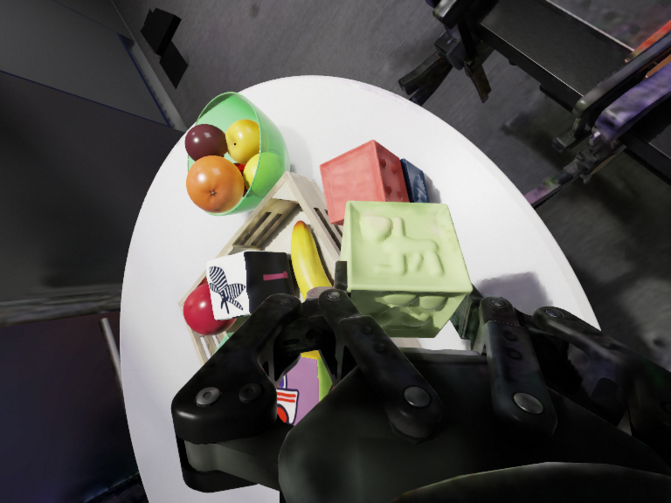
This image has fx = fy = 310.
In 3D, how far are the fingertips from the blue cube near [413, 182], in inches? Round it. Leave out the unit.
6
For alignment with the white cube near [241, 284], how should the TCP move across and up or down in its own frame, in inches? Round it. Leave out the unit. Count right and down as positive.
[-6, 4]
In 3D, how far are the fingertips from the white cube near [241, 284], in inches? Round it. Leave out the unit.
9
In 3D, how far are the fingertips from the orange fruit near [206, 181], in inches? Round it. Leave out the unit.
11
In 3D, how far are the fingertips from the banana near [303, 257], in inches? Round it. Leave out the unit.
8
